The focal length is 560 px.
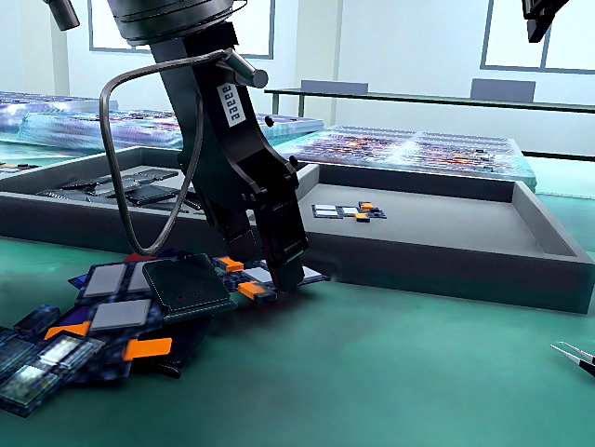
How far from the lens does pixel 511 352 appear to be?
0.983 ft

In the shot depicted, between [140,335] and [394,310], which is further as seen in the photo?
[394,310]

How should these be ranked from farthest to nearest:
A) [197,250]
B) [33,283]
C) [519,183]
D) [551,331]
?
[519,183] > [197,250] > [33,283] > [551,331]

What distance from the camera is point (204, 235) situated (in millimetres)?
401

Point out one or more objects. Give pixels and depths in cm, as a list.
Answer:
- circuit board (49, 366): 24.9 cm
- clear tray (133, 137): 81.7 cm
- dark grey plate (157, 172): 67.4 cm

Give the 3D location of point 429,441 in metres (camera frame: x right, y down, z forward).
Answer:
(0.053, 0.087, 0.222)

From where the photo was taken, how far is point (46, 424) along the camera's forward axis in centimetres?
22.1

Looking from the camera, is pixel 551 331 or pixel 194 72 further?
pixel 551 331

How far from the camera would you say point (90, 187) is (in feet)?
1.87

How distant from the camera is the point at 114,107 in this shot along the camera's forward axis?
1338mm

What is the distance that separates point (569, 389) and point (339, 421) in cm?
11.7

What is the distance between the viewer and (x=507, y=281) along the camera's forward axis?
0.36m

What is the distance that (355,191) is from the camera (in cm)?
64.8

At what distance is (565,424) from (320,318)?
13.9cm

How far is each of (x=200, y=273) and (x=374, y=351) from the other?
10.2 cm

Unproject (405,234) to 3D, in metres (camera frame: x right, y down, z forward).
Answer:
(0.094, 0.009, 0.481)

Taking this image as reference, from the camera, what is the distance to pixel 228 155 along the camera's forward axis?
0.919ft

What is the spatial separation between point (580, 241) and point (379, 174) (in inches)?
9.04
